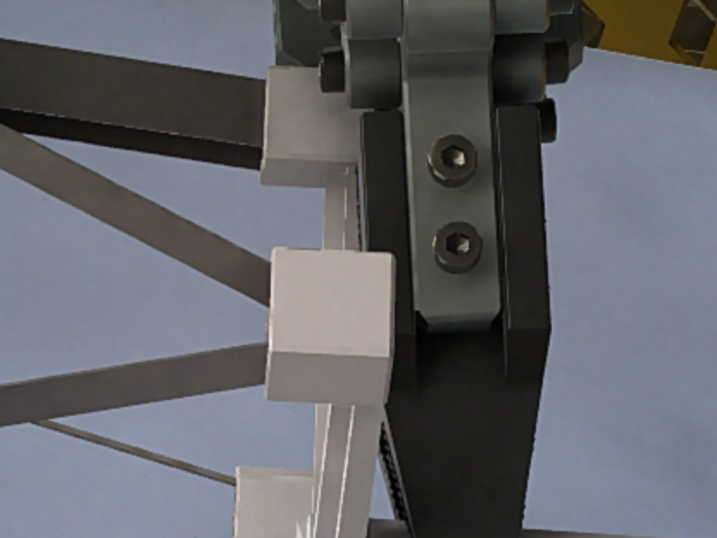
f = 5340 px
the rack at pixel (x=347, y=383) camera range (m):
0.557
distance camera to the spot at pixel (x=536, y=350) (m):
0.595
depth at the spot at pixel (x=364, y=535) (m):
0.588
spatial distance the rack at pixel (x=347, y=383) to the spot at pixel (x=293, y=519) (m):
0.095
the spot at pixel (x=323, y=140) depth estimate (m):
0.610
